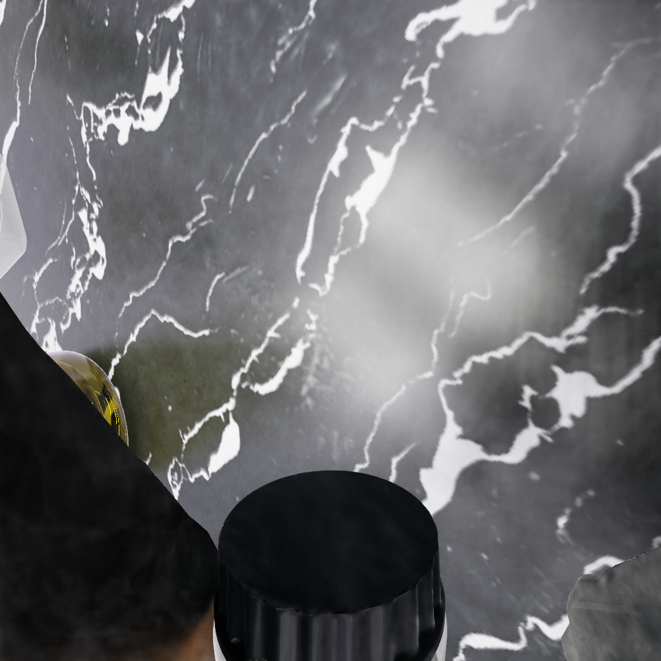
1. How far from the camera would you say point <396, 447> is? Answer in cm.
About 10.3 cm.
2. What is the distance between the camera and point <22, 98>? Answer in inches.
About 7.4 in.
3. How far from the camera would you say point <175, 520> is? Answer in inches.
About 1.5 in.
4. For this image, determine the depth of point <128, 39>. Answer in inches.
About 5.6 in.
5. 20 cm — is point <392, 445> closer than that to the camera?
Yes.
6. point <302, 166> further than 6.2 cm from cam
Yes.
